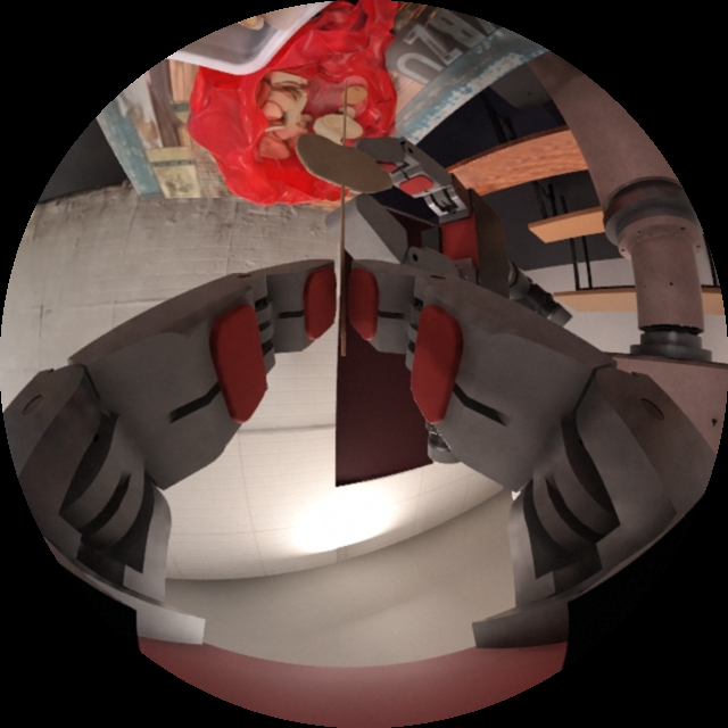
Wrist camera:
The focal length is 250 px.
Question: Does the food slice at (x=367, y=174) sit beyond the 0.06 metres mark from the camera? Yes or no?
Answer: yes

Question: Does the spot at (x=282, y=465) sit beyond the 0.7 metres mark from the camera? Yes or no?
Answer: yes

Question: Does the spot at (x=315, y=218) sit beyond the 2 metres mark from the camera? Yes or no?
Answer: no

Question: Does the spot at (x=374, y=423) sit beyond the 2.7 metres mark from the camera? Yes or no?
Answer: no

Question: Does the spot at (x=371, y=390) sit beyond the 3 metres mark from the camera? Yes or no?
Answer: no

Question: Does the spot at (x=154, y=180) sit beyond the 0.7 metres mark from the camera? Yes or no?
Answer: no

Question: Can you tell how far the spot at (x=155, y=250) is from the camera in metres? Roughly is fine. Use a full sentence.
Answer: The depth at the spot at (x=155, y=250) is 1.0 metres.

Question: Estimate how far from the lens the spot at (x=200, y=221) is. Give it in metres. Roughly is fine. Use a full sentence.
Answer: The camera is separated from the spot at (x=200, y=221) by 1.1 metres.

